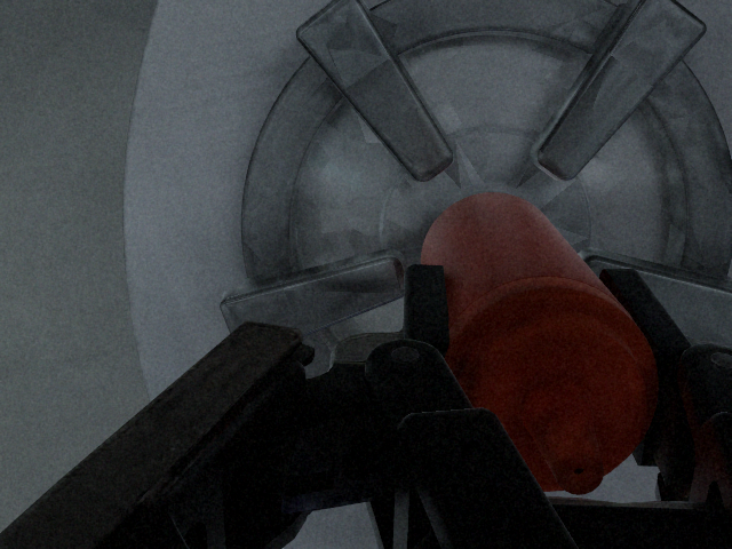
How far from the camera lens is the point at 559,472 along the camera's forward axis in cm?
11.1

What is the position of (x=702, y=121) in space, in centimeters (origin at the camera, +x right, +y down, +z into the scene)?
(8.6, -3.9, 21.5)

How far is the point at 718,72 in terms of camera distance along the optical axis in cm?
22.3

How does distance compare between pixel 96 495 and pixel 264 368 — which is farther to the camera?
pixel 264 368

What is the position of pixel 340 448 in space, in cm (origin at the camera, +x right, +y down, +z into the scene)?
(-0.4, 2.5, 12.0)

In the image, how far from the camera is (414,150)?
0.206 meters

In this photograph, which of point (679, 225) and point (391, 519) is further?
point (679, 225)

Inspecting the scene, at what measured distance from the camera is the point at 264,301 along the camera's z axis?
215 millimetres

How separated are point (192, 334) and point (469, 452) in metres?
0.162

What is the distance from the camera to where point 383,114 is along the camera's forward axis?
0.666 feet

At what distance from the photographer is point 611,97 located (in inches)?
7.89

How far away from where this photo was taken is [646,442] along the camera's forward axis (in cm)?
13.9

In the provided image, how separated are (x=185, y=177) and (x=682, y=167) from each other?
0.433ft

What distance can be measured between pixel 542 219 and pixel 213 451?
11.3 cm

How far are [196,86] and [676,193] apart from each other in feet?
0.432

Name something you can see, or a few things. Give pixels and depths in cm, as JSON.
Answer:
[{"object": "red ketchup bottle", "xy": [531, 245], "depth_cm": 15.7}]

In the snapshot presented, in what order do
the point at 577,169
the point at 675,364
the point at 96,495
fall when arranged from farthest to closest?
the point at 577,169
the point at 675,364
the point at 96,495

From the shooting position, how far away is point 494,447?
0.316 ft
